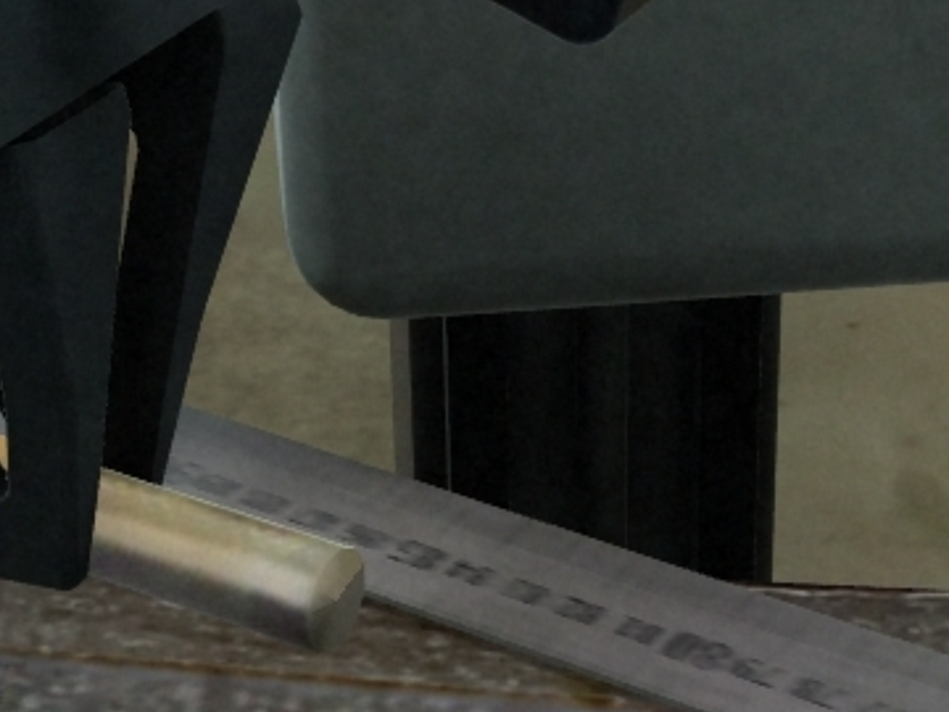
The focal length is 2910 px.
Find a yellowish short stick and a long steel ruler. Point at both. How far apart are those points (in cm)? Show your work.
Yellowish short stick: at (254, 586), depth ≈ 35.9 cm
Long steel ruler: at (615, 605), depth ≈ 43.9 cm
Difference across the image ≈ 5.6 cm
Depth difference = 43.9 − 35.9 = 8.0 cm
Straight-line distance = √(difference across the image² + depth difference²) = √(5.6² + 8.0²) = 9.8 cm
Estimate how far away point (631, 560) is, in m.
0.450
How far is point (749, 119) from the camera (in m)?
0.616
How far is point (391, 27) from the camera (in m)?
0.603
